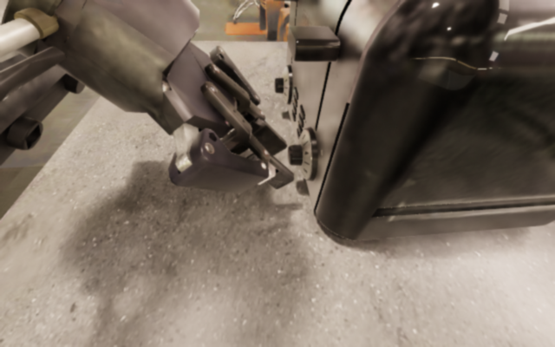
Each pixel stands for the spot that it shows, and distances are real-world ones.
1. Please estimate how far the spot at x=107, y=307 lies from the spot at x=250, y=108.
18.7 cm
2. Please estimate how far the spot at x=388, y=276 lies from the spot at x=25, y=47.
26.0 cm
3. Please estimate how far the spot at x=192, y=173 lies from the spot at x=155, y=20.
7.1 cm
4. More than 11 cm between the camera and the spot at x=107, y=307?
yes
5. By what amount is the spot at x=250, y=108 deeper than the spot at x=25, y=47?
9.2 cm
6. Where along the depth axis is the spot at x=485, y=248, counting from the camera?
20.6 cm
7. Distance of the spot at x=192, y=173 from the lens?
10.9 cm
